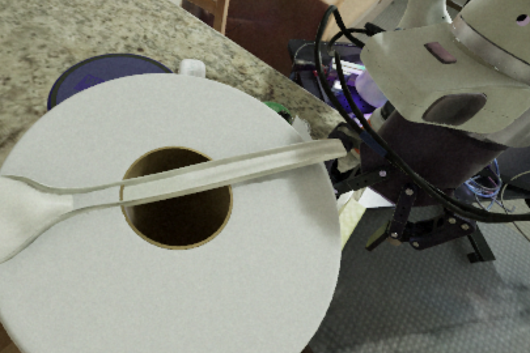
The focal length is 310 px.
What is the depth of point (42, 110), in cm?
45.3
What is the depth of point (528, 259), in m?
1.578
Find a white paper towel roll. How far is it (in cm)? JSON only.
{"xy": [238, 279], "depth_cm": 10.6}
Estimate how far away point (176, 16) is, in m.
0.632
